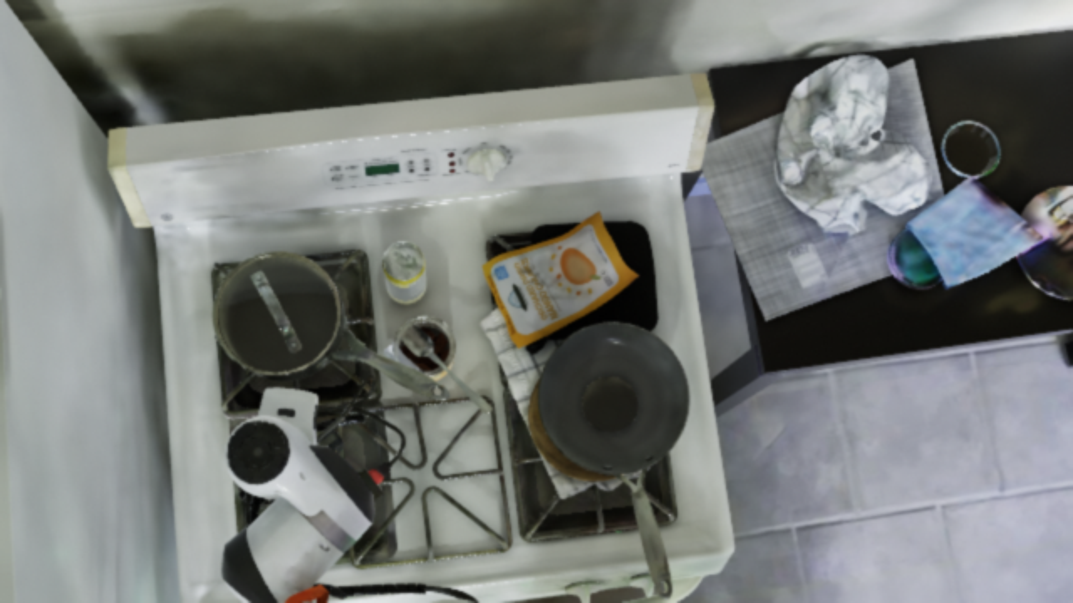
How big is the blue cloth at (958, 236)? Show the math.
Physical span ~ 15.3 cm
Edges: (930, 254), (1009, 206)
Span in the image = sqrt((1009 - 930)**2 + (254 - 206)**2) = 92 px
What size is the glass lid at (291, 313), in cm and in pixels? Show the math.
Physical span ~ 16.6 cm
Edges: (213, 313), (340, 313)
Span in the image = 340 - 213 = 127 px
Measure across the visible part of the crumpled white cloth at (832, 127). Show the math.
Physical span ~ 22.1 cm
Edges: (809, 75), (865, 199)
Span in the image = sqrt((865 - 809)**2 + (199 - 75)**2) = 136 px
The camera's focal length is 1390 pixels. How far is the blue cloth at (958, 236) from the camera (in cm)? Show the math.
Depth = focal length * physical span / span in the image = 1390 * 15.3 / 92 = 231.2 cm
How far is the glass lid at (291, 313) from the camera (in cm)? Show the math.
Depth = focal length * physical span / span in the image = 1390 * 16.6 / 127 = 181.7 cm
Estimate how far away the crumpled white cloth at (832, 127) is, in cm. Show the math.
Depth = focal length * physical span / span in the image = 1390 * 22.1 / 136 = 225.9 cm
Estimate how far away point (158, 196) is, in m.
1.779
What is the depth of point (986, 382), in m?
2.941
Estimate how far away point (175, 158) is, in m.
1.715
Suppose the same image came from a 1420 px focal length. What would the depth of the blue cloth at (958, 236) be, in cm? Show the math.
Depth = focal length * physical span / span in the image = 1420 * 15.3 / 92 = 236.2 cm
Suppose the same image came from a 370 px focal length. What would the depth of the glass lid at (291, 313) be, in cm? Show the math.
Depth = focal length * physical span / span in the image = 370 * 16.6 / 127 = 48.4 cm
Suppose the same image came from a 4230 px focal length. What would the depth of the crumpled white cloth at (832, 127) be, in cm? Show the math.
Depth = focal length * physical span / span in the image = 4230 * 22.1 / 136 = 687.4 cm
